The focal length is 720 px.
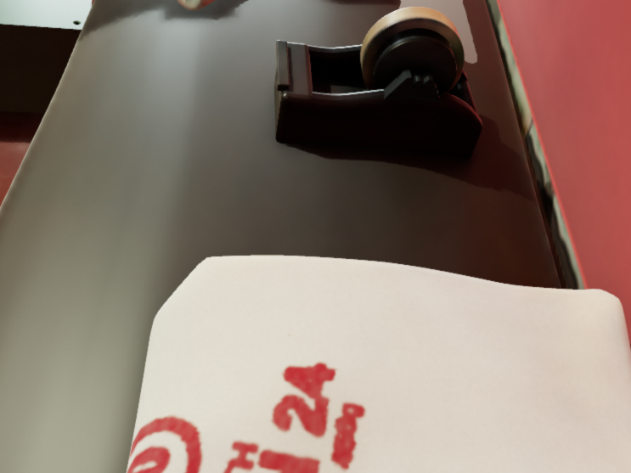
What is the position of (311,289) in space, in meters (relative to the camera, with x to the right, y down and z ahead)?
(-0.002, 0.034, 0.469)

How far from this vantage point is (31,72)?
1.353m

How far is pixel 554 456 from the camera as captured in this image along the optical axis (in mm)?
397

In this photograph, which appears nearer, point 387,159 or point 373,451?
point 373,451

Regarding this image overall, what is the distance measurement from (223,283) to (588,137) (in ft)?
1.196

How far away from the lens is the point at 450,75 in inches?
25.02

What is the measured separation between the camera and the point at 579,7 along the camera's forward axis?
0.680 meters

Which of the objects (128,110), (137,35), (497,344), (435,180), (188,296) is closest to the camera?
(497,344)

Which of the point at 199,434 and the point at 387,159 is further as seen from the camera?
the point at 387,159

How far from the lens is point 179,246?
22.51 inches

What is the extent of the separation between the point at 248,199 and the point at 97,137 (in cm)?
17.0

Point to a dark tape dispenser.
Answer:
(325,98)

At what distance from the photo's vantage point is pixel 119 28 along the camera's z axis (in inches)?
31.97

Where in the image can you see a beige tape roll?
(436,21)

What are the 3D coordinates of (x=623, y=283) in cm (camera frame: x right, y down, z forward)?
(24.4, 3.7, 54.7)

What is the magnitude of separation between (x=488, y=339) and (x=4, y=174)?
1.159 metres

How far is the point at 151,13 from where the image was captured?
32.40 inches

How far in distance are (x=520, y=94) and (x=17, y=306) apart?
575 mm

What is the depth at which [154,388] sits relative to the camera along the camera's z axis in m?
0.424
